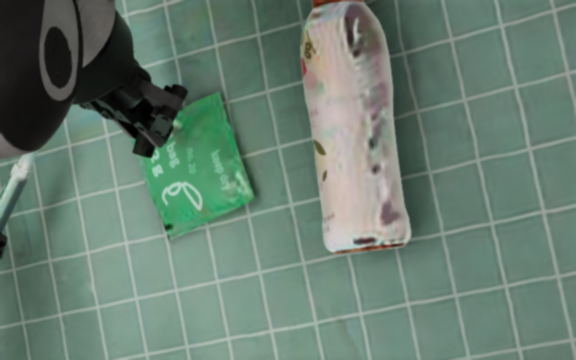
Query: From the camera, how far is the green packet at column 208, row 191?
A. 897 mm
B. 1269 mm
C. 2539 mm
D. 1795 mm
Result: A
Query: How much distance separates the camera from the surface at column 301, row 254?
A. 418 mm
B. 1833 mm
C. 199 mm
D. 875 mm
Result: D
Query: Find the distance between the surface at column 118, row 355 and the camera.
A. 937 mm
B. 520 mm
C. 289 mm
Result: A
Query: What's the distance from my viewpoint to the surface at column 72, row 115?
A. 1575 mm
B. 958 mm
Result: B
